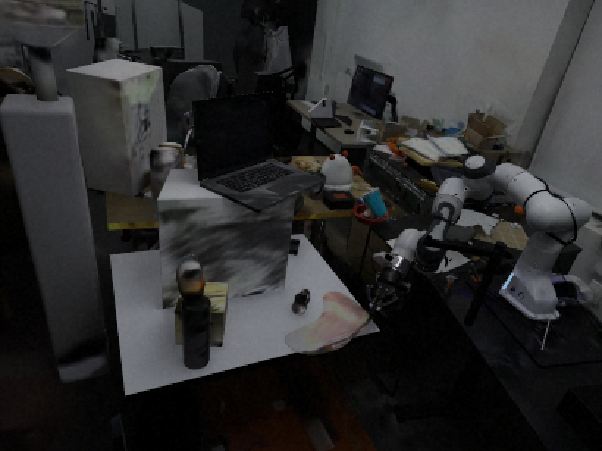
Need the farther of the blue cup near (378, 212) and the laptop from the camera.
blue cup

In terms of distance to the camera, which is greater: the pink cloth near (334, 329) or the open cardboard box near (489, 132)?
open cardboard box

To grasp the tall flask near (197, 310), what opening width is needed? (Unit: centimetres) Just the number.
7

The tall flask near (197, 310) or the white towel near (473, 218): which one is nearer the camera?
tall flask

